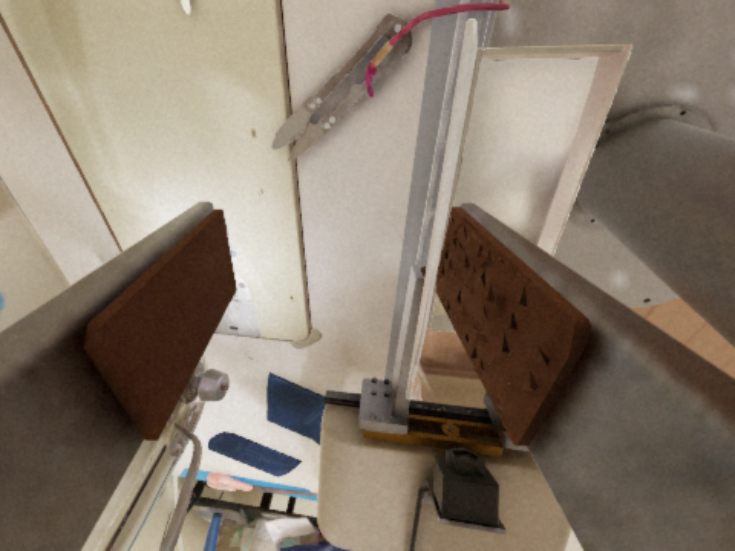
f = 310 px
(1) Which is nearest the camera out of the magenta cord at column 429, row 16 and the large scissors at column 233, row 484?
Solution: The magenta cord.
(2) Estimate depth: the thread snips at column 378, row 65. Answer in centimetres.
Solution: About 17.5 centimetres.
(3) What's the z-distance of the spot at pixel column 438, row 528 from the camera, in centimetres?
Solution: About 18.6 centimetres.
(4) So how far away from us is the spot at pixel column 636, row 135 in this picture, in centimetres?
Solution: About 48.9 centimetres.
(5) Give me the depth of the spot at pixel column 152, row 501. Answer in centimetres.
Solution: About 16.4 centimetres.
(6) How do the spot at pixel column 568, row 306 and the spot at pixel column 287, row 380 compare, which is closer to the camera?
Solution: The spot at pixel column 568, row 306.
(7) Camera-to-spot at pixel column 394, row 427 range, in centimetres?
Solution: About 17.2 centimetres.
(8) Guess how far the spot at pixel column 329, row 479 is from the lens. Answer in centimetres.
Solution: About 18.5 centimetres.
